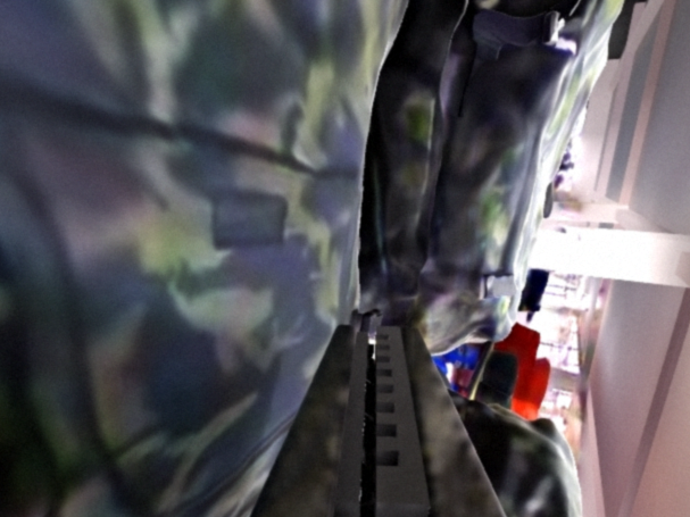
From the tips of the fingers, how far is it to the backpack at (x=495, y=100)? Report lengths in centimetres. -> Around 38.6 centimetres
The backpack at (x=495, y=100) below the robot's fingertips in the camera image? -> No
